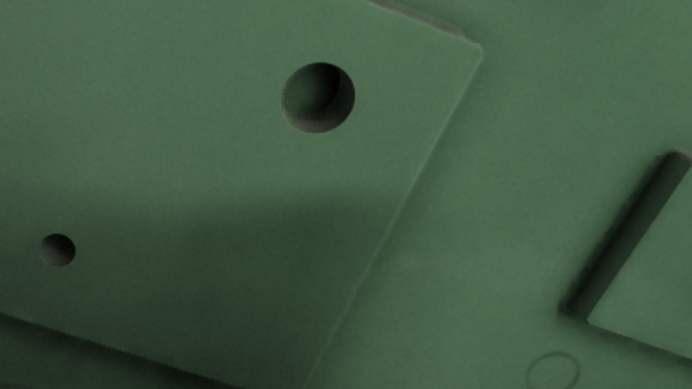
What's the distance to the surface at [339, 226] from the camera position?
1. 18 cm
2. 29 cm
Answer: 1. 18 cm
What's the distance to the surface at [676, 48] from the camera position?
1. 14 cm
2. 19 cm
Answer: 2. 19 cm
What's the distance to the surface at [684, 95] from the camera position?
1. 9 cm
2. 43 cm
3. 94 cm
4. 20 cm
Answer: 4. 20 cm
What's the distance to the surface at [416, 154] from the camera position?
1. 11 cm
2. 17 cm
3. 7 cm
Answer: 2. 17 cm
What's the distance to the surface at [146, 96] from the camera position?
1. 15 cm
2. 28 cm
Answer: 1. 15 cm
